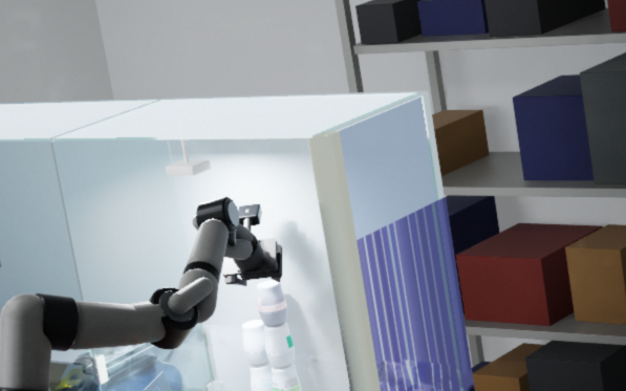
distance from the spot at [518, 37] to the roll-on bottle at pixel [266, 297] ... 1.83 m
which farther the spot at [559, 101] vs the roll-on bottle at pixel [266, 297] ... the spot at [559, 101]
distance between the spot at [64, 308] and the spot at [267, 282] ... 0.69 m
